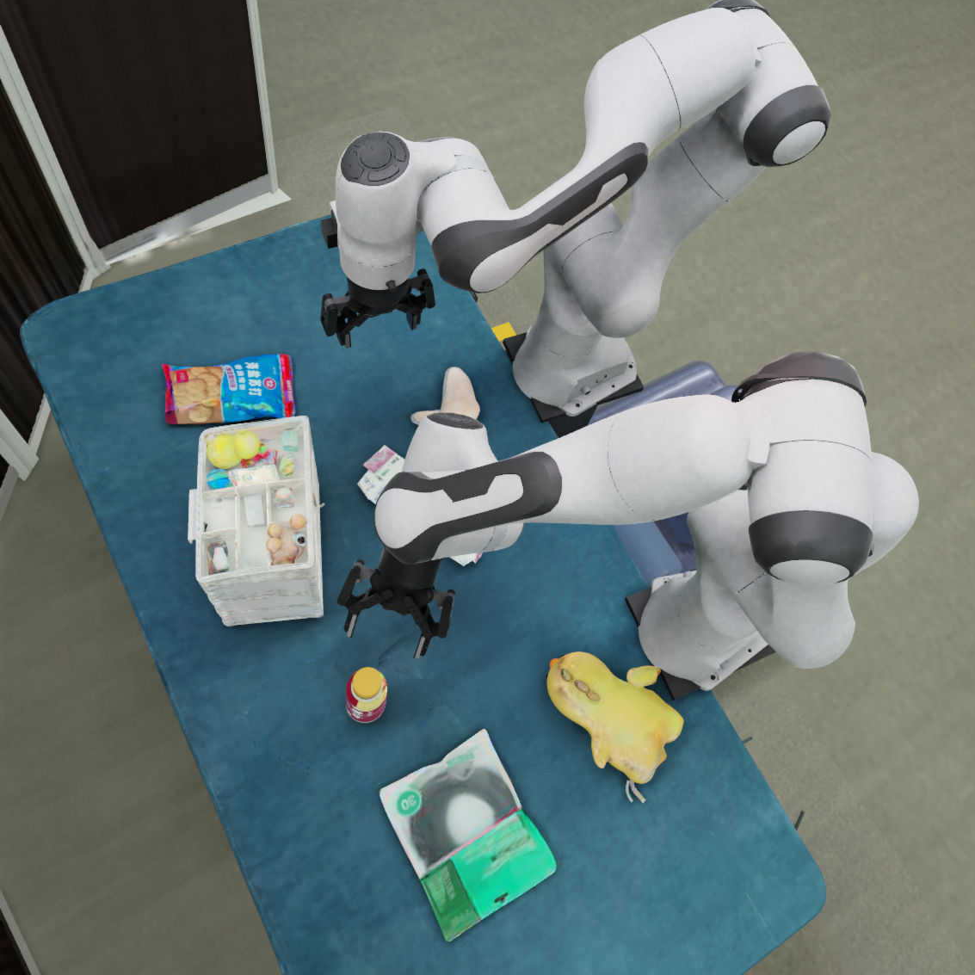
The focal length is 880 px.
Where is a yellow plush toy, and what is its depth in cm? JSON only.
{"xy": [617, 705], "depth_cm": 124.8}
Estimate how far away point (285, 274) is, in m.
1.551
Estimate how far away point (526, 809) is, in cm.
124.3
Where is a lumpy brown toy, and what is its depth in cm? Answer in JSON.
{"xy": [283, 540], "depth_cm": 110.0}
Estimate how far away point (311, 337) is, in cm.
150.6
